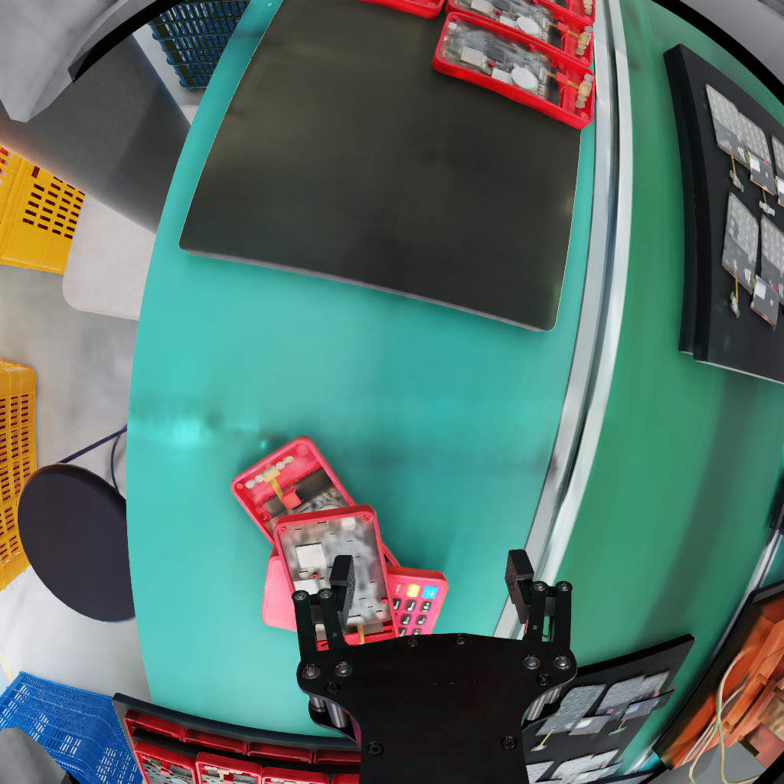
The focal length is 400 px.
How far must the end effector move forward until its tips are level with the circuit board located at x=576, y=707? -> 7.9cm more.
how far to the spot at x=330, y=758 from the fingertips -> The fingertips are 29.4cm from the spot at x=330, y=758.
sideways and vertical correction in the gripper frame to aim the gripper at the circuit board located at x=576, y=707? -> In the gripper's frame, pointing the fingers straight at the circuit board located at x=576, y=707 calls for a shift of 18.7cm to the right and 30.1cm down.
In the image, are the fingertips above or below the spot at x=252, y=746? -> The fingertips appear above the spot at x=252, y=746 in the image.
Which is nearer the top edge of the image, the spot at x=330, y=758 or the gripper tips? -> The gripper tips are nearer the top of the image than the spot at x=330, y=758.
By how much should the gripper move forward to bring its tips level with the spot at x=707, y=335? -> Around 13.5cm forward.
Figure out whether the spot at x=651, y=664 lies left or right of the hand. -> Confirmed: right.
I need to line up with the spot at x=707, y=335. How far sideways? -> Roughly 24.4cm to the right.
